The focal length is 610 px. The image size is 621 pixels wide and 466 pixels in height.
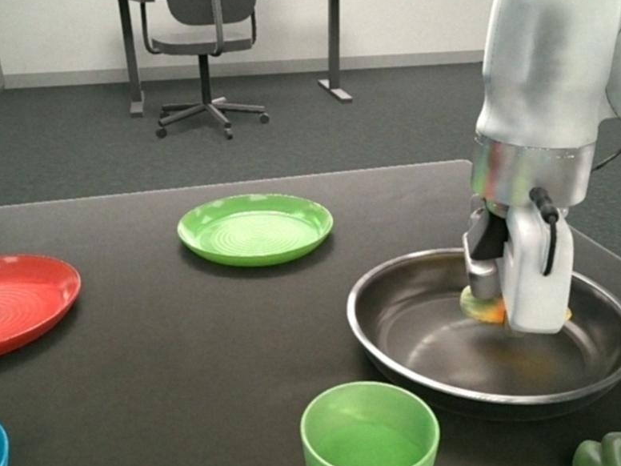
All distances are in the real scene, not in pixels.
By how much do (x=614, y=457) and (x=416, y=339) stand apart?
21.0cm

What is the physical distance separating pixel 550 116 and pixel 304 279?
12.54 inches

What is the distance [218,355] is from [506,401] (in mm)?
247

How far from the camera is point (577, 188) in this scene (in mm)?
452

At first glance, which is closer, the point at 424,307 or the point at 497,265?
the point at 497,265

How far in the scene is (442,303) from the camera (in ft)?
1.98

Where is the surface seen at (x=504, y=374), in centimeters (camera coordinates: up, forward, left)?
(-11.6, 49.8, -15.9)

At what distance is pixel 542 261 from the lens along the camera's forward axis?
1.325ft

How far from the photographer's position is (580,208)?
228.4 cm

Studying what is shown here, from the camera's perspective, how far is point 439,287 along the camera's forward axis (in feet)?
2.03

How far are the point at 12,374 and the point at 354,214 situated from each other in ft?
1.49

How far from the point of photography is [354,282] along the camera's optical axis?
2.140ft

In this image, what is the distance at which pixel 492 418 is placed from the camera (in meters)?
0.44

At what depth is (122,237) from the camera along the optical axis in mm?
769

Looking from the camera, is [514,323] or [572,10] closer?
[572,10]

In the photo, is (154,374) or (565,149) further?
(154,374)

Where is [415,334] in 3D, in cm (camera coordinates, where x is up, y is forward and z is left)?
(-9.2, 55.4, -9.6)
